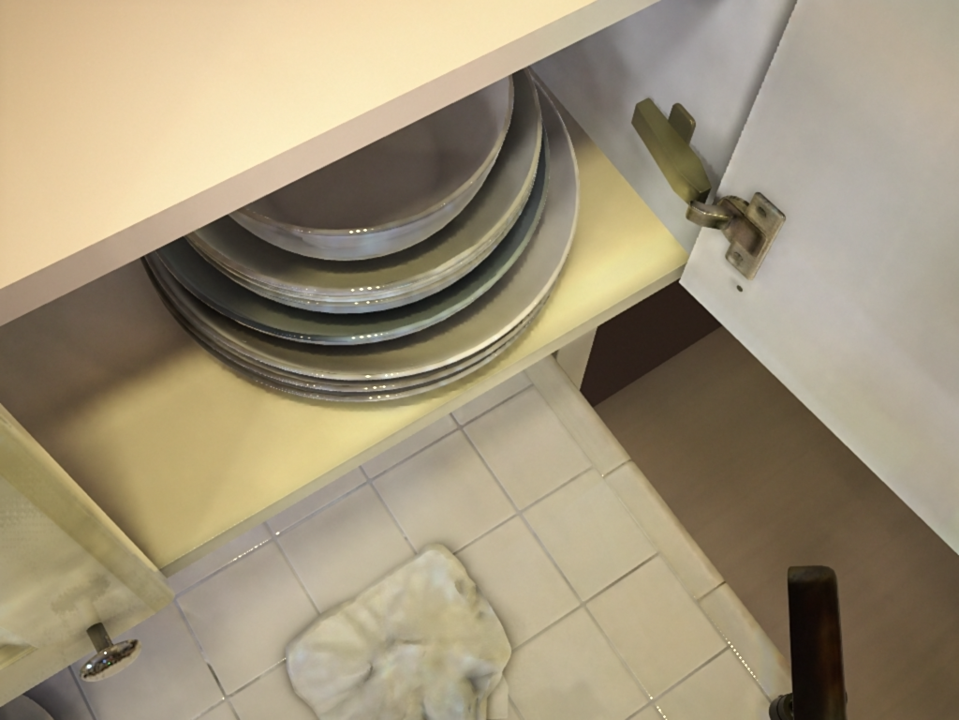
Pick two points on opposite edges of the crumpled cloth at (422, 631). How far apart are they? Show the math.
Real span ≈ 19.6 cm
Opposite edges: (300, 631), (504, 631)
Apparent span = 504 - 300 = 204 px
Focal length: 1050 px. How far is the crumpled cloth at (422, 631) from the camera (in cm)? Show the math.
Distance = focal length · real span / apparent span = 1050 · 19.6 / 204 = 100.9 cm
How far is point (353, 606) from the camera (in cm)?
102.0
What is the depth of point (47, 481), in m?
0.376
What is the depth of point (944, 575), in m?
2.007
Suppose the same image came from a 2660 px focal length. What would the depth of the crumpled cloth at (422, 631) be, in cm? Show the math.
Distance = focal length · real span / apparent span = 2660 · 19.6 / 204 = 255.6 cm
